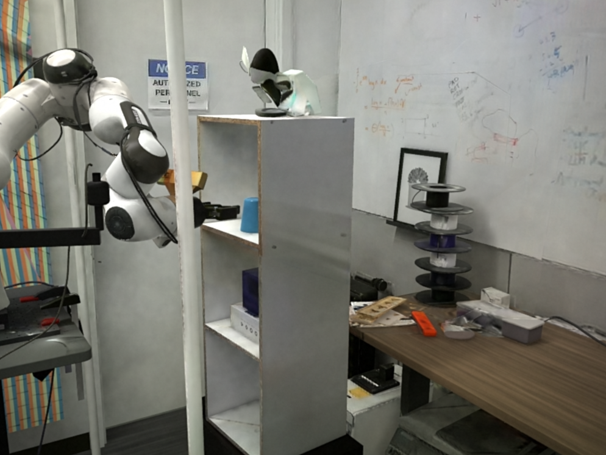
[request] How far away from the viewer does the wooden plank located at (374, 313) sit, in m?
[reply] Approximately 1.98 m
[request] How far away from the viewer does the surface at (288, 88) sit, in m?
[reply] Approximately 1.49 m
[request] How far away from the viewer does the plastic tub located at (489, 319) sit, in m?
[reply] Approximately 1.91 m
